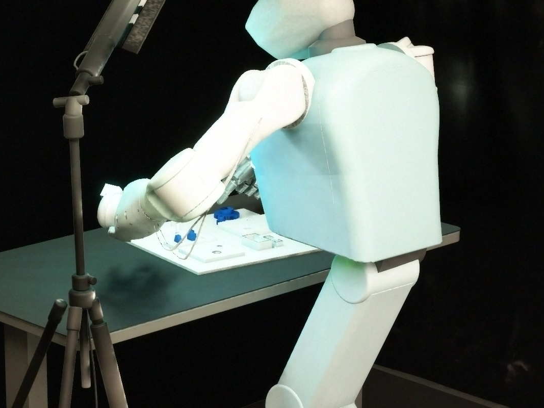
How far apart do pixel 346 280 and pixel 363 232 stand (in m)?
0.138

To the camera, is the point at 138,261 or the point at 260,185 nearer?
the point at 260,185

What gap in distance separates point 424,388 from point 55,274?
1.747 m

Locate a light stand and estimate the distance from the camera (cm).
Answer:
(114, 31), 385.0 cm

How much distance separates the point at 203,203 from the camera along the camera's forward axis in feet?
12.146

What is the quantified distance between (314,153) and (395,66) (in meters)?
0.251

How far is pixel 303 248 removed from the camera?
4436 mm

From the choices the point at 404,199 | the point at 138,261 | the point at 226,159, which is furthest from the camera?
the point at 138,261

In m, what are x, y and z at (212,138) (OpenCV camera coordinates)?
(-0.115, -0.126, 3.755)

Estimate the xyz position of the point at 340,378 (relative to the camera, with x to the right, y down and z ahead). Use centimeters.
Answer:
(14.6, 37.3, 413.8)

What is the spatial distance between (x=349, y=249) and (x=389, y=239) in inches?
3.55

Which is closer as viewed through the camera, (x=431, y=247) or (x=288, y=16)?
(x=288, y=16)

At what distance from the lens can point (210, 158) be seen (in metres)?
3.728

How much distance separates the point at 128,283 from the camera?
4.191m

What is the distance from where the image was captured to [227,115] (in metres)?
3.810

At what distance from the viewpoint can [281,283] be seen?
4.210 m

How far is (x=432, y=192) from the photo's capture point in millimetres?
4050

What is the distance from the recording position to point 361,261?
391.8cm
